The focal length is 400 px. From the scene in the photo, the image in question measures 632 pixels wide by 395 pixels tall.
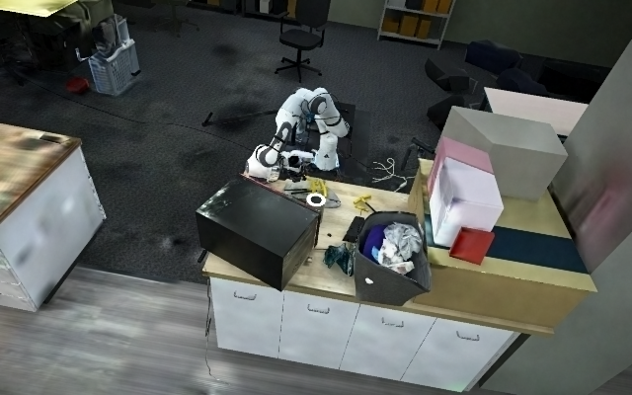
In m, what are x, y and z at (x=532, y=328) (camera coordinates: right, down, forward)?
(1.016, 0.613, 1.887)

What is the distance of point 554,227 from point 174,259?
2.458 m

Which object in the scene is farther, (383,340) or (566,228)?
(383,340)

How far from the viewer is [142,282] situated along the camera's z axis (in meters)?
2.816

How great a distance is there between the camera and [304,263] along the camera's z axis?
2023 millimetres

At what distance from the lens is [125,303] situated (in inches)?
105.80

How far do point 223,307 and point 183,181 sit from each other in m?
1.787

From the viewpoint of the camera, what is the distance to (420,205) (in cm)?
207.0

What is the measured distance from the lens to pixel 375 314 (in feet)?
6.530

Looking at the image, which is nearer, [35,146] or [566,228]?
[566,228]

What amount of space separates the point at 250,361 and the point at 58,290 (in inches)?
54.62

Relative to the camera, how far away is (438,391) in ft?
8.227

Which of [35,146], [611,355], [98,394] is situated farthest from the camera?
[35,146]

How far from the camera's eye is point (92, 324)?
100.67 inches

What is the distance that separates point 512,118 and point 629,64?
507 millimetres

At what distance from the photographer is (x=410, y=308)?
1898 mm

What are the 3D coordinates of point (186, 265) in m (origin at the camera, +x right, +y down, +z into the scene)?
(-0.957, 0.498, 2.966)
